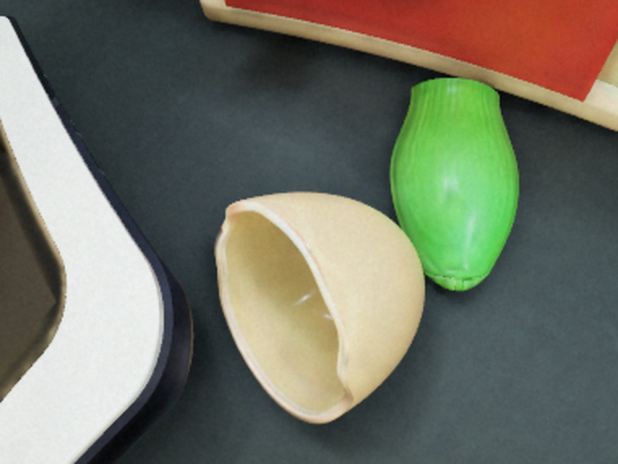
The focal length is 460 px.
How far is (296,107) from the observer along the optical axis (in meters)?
0.133

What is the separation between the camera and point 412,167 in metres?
0.111

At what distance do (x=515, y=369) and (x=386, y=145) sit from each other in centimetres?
6.7

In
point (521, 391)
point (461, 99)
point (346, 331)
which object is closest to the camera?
point (346, 331)

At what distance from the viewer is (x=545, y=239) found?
106mm

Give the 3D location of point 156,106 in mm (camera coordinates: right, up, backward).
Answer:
(-51, 40, -142)

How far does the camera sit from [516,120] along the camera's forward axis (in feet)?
0.396

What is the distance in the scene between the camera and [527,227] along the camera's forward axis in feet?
0.355

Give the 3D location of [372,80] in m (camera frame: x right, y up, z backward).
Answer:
(0.018, 0.045, -0.133)

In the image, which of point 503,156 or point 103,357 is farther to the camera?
point 503,156

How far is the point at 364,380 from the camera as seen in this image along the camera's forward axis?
7.1 cm

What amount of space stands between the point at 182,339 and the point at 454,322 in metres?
0.061

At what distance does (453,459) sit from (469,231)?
5.3 centimetres

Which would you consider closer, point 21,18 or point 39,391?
point 39,391

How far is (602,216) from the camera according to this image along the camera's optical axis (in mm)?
106

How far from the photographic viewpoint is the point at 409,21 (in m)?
0.112

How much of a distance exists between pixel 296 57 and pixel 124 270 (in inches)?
3.54
